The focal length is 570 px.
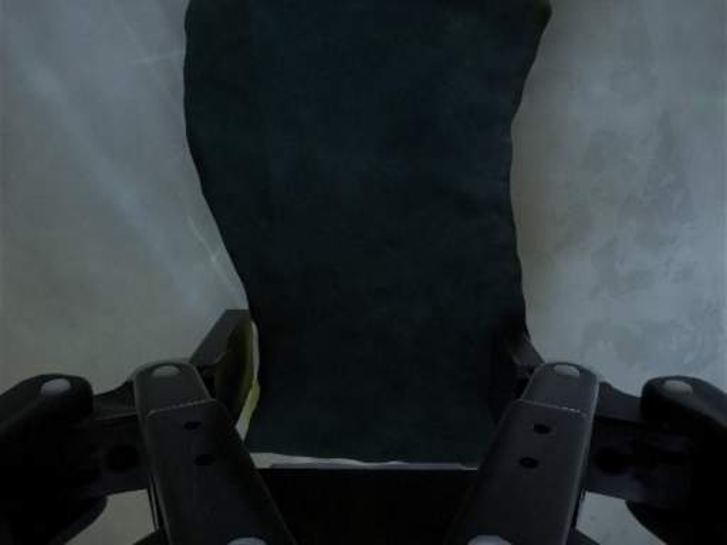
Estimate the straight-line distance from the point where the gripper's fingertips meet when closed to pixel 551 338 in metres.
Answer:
0.069

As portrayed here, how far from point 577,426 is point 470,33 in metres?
0.073

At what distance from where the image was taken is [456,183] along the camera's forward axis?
0.395ft

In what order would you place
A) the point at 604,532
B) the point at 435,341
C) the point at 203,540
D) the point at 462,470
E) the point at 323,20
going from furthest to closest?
the point at 604,532
the point at 435,341
the point at 323,20
the point at 462,470
the point at 203,540

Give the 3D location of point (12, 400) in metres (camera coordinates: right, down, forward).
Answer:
(-0.060, 0.022, 0.097)

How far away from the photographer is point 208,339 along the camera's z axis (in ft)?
0.424

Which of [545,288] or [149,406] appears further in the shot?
[545,288]

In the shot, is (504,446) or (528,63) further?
(528,63)

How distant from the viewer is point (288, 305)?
0.133 metres

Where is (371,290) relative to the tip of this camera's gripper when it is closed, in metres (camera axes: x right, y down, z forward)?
(0.001, -0.014, -0.028)

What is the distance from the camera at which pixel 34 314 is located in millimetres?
184

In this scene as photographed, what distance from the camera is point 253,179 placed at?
12.1 cm

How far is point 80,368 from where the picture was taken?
7.58 inches

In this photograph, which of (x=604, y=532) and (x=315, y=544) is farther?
(x=604, y=532)

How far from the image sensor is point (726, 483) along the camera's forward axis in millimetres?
97

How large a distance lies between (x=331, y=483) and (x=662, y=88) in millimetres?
142

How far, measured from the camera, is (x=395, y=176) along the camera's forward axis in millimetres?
120

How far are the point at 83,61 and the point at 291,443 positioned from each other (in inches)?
4.58

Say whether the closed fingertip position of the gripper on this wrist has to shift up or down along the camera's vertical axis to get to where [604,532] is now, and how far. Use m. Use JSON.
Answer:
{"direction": "down", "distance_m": 0.086}

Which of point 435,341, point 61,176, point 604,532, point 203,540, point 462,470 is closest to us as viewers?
point 203,540

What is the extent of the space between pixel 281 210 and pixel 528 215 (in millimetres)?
84

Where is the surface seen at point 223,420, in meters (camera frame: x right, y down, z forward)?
(-0.020, 0.022, 0.083)

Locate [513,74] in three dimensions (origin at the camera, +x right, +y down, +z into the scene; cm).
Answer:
(2.9, -3.9, 11.1)

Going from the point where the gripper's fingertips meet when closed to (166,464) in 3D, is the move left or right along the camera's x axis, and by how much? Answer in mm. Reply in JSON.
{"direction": "left", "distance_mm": 26}

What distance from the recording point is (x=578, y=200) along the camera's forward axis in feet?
0.561

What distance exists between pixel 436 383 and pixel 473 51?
3.03 inches

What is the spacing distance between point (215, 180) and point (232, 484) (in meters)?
0.071
